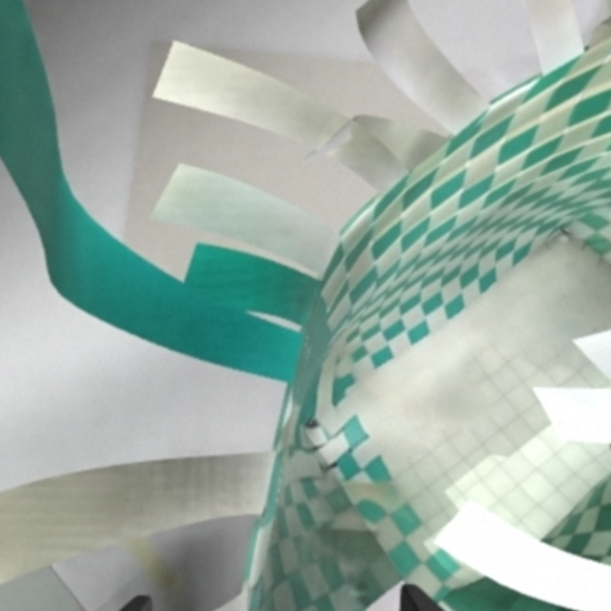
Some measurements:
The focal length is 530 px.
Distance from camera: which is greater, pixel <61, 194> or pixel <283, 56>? Pixel <283, 56>
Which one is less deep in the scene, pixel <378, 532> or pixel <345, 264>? Pixel <345, 264>
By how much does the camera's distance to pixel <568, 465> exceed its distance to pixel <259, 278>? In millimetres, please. Approximately 184 mm
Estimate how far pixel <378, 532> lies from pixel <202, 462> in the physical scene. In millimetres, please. Approximately 200 mm
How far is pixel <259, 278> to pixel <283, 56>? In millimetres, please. Approximately 264 mm
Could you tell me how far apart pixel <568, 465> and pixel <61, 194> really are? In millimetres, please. Approximately 313 mm
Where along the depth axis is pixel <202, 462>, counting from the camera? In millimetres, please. Approximately 106 mm
